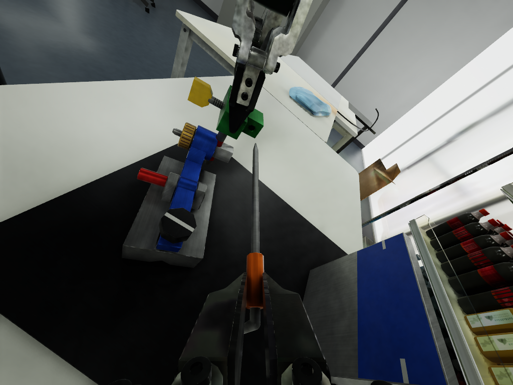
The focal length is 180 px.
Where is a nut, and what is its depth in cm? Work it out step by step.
Position in the image: (188, 139)
Edge pixels: (182, 148), (191, 124)
Size in the image = sqrt((191 - 182)**2 + (148 - 124)**2) = 26 px
Real size ~ 2.8 cm
Depth = focal length * real size / size in the image = 180 * 2.8 / 26 = 19.4 cm
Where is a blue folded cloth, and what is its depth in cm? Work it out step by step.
Position in the image: (318, 105)
Edge pixels: (291, 87), (328, 115)
Size in the image = sqrt((328 - 291)**2 + (115 - 87)**2) = 46 px
Real size ~ 25.4 cm
Depth = focal length * real size / size in the image = 180 * 25.4 / 46 = 99.4 cm
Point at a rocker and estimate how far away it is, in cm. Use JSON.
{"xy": [175, 232], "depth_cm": 13.1}
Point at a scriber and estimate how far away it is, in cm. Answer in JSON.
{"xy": [256, 302], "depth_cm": 8.6}
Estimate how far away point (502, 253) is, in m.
0.67
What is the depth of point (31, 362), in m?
0.12
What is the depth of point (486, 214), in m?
0.81
